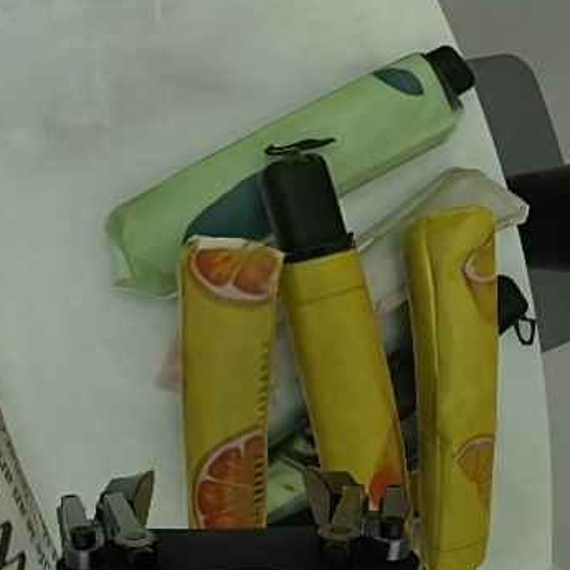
The Euclidean distance from the yellow umbrella sleeve seen at x=230, y=437 to the spot at x=134, y=433 measures 12.3 cm.
Of the yellow umbrella sleeve seen at x=230, y=437 and the spot at x=154, y=240, nearest the camera position is the yellow umbrella sleeve seen at x=230, y=437.
The actual distance between the spot at x=118, y=68 and the spot at x=451, y=258 is close to 24.7 cm.
The spot at x=174, y=33 lies at roughly 32.6 cm from the camera.
